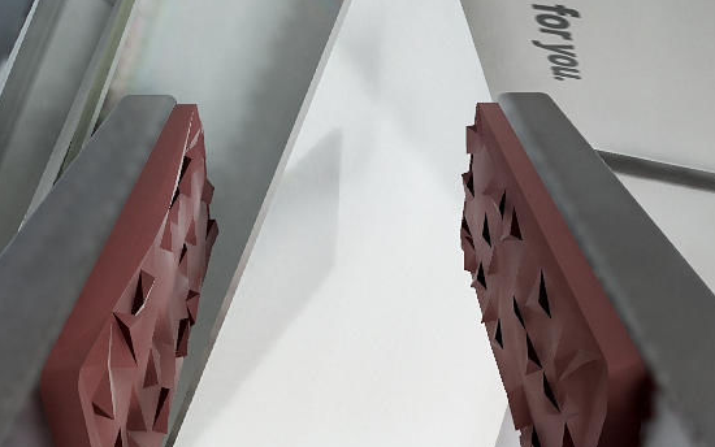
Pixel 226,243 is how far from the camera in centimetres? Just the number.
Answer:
10.4
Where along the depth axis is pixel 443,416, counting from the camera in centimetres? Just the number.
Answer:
18.6
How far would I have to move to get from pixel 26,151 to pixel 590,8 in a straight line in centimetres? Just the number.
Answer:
7.9
